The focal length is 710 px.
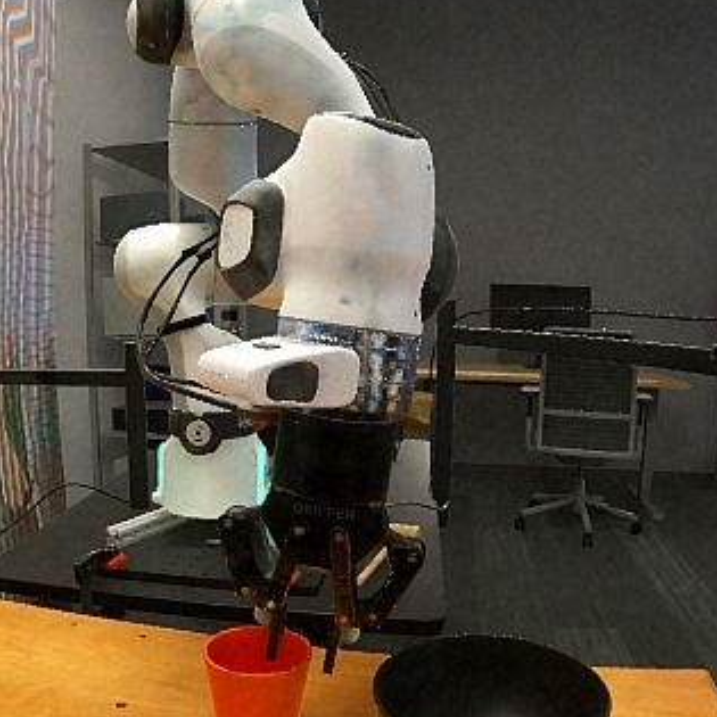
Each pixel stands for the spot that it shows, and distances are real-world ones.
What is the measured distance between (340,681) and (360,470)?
27.1 centimetres

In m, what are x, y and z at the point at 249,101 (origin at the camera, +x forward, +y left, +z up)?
(0.592, 0.089, 0.229)

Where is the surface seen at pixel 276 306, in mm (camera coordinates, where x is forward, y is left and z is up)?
(491, 57, 37)

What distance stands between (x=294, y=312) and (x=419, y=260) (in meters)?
0.08

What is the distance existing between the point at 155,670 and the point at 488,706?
0.29m

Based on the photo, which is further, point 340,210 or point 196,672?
point 196,672

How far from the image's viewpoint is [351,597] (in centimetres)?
43.1

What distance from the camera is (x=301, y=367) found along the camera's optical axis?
14.85 inches

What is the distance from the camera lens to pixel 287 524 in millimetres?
435

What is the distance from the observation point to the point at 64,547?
35.72 inches

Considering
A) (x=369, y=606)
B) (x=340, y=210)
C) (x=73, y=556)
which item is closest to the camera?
(x=340, y=210)

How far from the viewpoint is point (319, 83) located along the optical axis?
0.57 metres

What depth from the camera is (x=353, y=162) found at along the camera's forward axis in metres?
0.39

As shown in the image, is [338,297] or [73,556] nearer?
[338,297]

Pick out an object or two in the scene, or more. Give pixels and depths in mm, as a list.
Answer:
- orange cup (262, 693): 427 mm

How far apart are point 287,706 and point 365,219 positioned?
12.68 inches

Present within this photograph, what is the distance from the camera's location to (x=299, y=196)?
40.8 centimetres

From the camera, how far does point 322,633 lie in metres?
1.76
